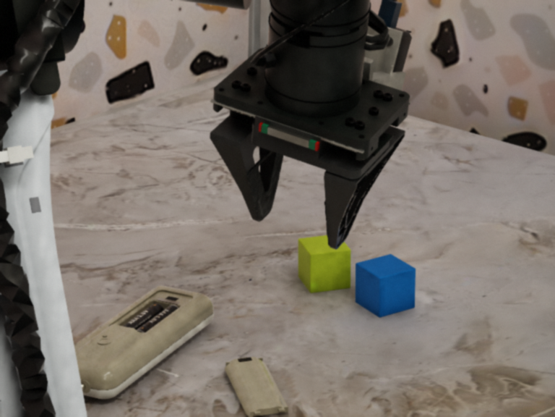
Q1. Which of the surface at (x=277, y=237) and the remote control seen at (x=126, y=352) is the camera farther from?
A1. The surface at (x=277, y=237)

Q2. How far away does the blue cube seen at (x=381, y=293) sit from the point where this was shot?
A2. Roughly 1.20 m

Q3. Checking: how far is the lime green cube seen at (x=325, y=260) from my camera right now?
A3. Roughly 1.23 m

